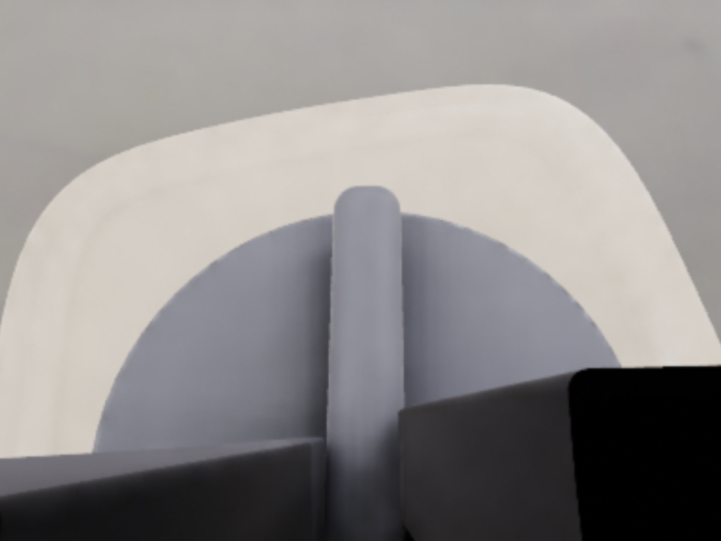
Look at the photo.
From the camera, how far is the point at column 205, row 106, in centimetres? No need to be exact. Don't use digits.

Forty-one centimetres.

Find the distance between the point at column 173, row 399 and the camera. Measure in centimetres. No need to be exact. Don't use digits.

Nine centimetres.

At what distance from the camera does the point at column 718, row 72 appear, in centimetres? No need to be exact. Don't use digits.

Forty-three centimetres.

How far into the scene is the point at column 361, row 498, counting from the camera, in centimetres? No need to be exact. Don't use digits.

Seven centimetres.

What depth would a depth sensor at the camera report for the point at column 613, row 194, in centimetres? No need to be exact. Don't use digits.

Nineteen centimetres.

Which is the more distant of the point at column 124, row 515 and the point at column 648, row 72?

The point at column 648, row 72.

